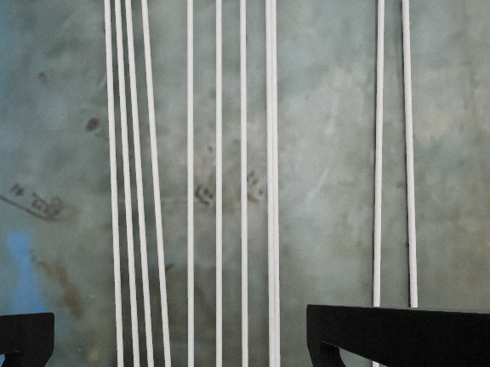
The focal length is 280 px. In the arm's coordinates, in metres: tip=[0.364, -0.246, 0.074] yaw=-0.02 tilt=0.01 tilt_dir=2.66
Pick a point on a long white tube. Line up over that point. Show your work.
Long white tube: at (411, 166)
Spot straight below the gripper: (189, 303)
Gap right in the picture ≈ 0.096 m
Gap up in the picture ≈ 0.059 m
Picture right, in the arm's axes = (cos(yaw), sin(yaw)) = (cos(-0.02), sin(-0.02)) = (1.000, -0.020)
Picture up, in the arm's axes = (-sin(yaw), cos(yaw)) = (0.020, 1.000)
Move = gap right × picture right + gap up × picture up = 0.096 × (1.000, -0.020) + 0.059 × (0.020, 1.000) = (0.097, 0.057) m
Goal = tip + move = (0.364, -0.246) + (0.097, 0.057) = (0.461, -0.189) m
Length of the move = √(0.097² + 0.057²) = 0.113 m
Lined up before moving (within 0.02 m)? 0.113 ≥ 0.02, so no
